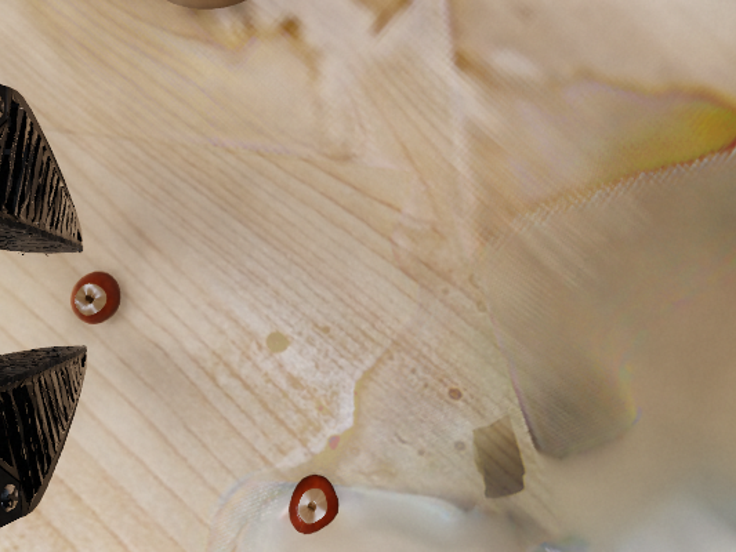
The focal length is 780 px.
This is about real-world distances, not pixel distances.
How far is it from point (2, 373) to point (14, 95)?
0.172 feet

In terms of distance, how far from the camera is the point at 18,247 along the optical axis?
17.9 centimetres

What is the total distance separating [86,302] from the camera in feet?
0.688

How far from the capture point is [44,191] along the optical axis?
0.537ft

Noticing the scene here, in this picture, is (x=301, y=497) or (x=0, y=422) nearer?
(x=0, y=422)

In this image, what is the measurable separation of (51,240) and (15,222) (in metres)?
0.021

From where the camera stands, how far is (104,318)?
21.3cm

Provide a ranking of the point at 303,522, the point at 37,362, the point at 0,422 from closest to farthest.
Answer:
1. the point at 0,422
2. the point at 37,362
3. the point at 303,522

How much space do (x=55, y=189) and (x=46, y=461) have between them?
0.189 feet

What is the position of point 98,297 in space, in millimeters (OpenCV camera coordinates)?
(-72, 6, 210)

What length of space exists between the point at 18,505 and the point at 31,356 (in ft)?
0.128

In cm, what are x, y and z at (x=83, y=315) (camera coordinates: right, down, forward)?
(-7.6, 1.0, 21.0)

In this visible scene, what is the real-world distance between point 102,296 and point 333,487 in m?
0.080

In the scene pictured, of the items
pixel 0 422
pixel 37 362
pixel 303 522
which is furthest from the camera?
pixel 303 522

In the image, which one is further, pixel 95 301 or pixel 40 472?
pixel 95 301

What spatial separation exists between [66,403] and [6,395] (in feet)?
0.093

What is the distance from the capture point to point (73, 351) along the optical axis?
0.595 ft

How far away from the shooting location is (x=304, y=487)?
8.20 inches

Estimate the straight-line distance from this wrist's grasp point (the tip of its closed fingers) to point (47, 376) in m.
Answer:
0.039

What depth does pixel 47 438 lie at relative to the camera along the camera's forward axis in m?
0.159

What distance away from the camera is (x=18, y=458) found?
0.485ft

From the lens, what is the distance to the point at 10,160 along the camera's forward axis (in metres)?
0.148

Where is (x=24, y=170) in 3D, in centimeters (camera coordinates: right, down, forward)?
(-6.6, -2.0, 15.2)

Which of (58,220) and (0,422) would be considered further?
(58,220)

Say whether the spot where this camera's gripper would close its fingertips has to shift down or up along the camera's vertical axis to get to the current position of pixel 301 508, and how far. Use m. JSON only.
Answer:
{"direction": "down", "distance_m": 0.056}

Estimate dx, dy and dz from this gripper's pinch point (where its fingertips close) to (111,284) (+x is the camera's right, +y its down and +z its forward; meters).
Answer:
(0.006, -0.003, 0.016)
